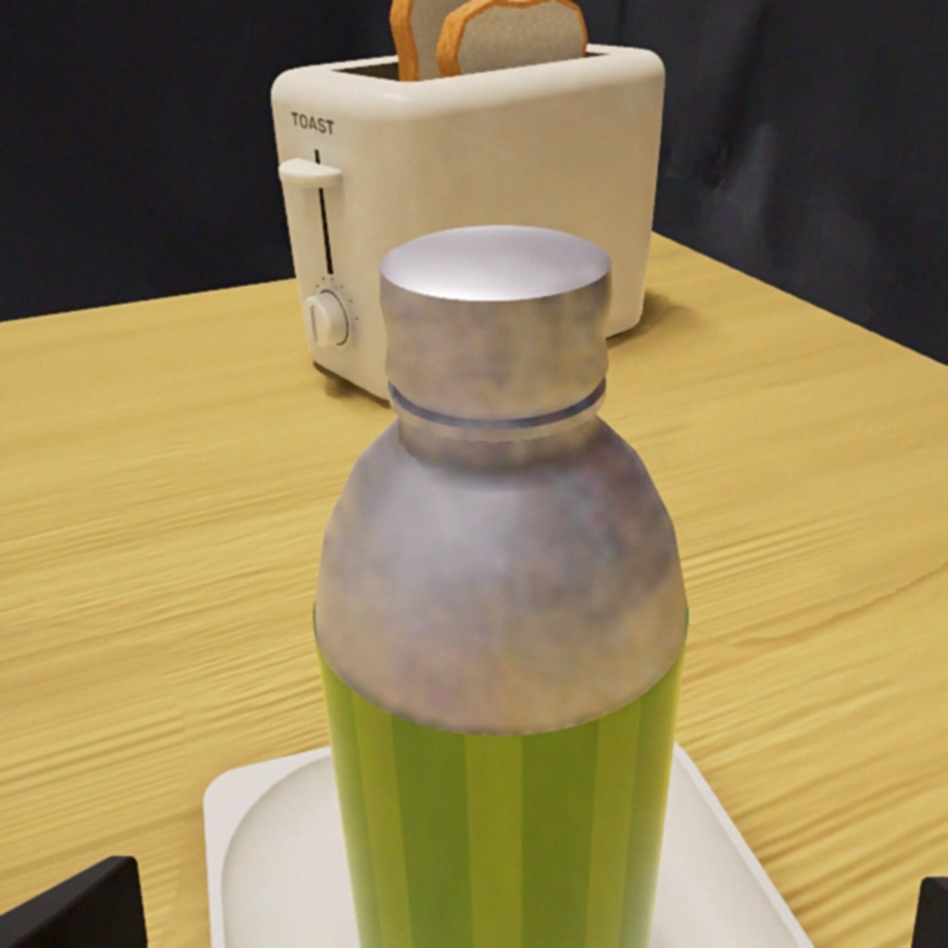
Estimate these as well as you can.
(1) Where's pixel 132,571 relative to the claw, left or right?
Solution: left
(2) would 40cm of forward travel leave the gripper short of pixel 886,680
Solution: No.
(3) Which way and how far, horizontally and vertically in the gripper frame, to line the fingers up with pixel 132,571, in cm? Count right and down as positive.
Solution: -15.7, 6.8
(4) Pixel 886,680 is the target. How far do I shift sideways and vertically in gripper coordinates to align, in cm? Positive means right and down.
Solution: 12.6, 7.9
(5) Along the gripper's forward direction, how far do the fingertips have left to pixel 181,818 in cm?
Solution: 14.1
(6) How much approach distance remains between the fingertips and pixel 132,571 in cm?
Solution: 25.8
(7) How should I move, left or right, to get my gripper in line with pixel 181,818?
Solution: left
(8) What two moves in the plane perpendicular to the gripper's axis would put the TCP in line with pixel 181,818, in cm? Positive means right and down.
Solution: -9.8, 9.6
